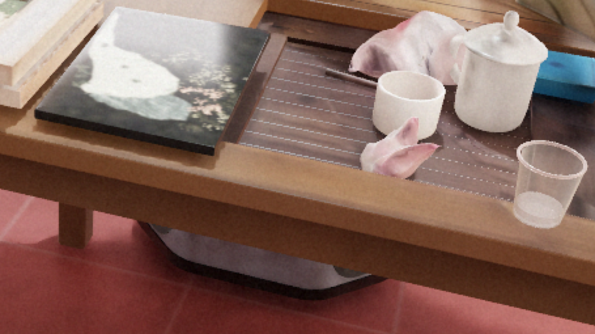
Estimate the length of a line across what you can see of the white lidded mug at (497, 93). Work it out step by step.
Physical size: about 8.2 cm
Edge pixels: (457, 86), (529, 100)
Apparent size = sqrt((529 - 457)^2 + (100 - 86)^2) = 73 px
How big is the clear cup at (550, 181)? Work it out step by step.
Physical size: about 8.3 cm
Edge pixels: (547, 227), (553, 141)
Apparent size = sqrt((553 - 547)^2 + (227 - 141)^2) = 86 px
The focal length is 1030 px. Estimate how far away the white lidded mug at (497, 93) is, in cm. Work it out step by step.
Distance = focal length * physical size / apparent size = 1030 * 8.2 / 73 = 115.7 cm
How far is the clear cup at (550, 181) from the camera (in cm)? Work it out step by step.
Distance = focal length * physical size / apparent size = 1030 * 8.3 / 86 = 99.4 cm
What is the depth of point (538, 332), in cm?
193.6
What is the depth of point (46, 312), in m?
1.888
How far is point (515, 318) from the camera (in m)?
1.964
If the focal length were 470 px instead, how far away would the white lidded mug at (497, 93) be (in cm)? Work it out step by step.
Distance = focal length * physical size / apparent size = 470 * 8.2 / 73 = 52.8 cm
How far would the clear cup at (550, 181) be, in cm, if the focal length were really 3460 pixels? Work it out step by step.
Distance = focal length * physical size / apparent size = 3460 * 8.3 / 86 = 333.9 cm
